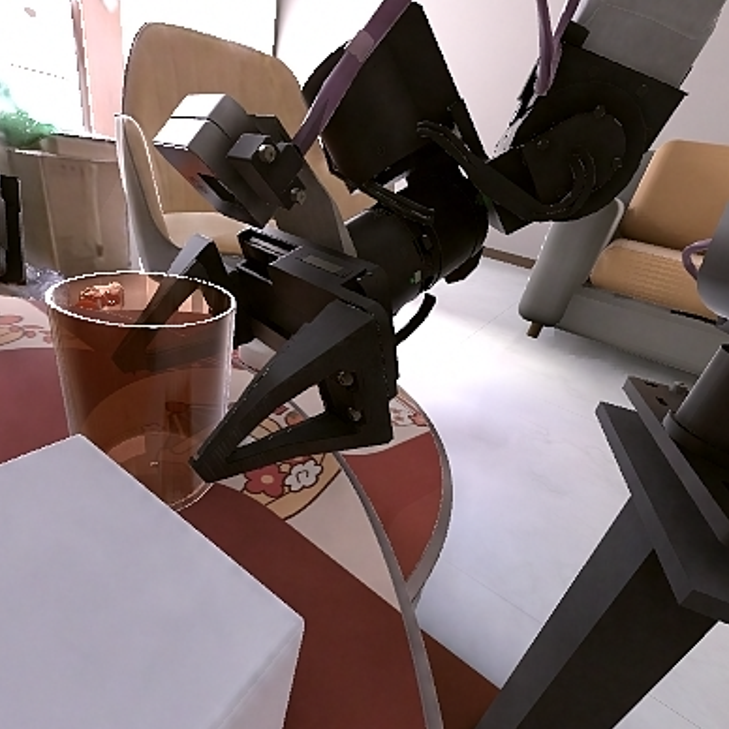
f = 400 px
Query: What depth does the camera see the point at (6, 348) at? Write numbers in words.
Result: two hundred fifty-nine millimetres
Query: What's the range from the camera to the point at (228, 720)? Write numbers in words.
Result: sixty-five millimetres
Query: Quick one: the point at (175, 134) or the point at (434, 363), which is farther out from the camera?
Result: the point at (434, 363)
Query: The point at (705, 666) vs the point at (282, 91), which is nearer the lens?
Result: the point at (705, 666)
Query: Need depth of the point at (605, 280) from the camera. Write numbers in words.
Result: one thousand six hundred forty-two millimetres
